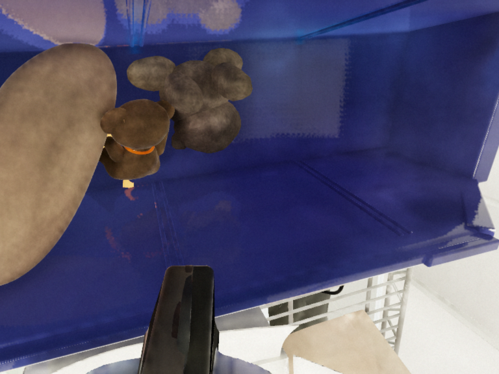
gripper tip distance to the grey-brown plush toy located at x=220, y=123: 12.7 centimetres.
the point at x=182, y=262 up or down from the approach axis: Down.
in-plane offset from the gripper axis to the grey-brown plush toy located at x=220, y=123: 1.2 centimetres right, then 3.5 centimetres up.
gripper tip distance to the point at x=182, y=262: 6.4 centimetres.
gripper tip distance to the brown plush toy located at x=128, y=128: 10.6 centimetres.
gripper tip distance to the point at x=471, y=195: 20.7 centimetres.
